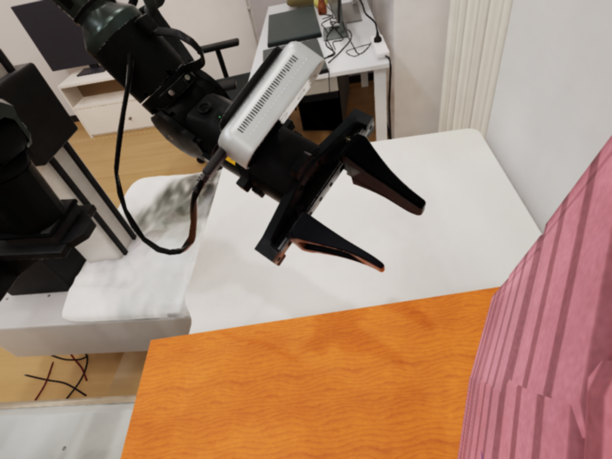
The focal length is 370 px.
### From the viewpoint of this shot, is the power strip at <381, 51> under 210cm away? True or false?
True

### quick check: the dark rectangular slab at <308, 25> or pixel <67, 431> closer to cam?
pixel <67, 431>

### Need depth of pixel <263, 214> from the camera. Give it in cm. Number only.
76.7

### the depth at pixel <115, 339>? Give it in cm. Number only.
113.3

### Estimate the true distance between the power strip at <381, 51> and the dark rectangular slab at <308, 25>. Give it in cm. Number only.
59.7

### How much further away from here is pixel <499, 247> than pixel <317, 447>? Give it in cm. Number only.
24.7

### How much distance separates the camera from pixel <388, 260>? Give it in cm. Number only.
62.7

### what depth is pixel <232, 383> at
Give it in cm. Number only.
42.0

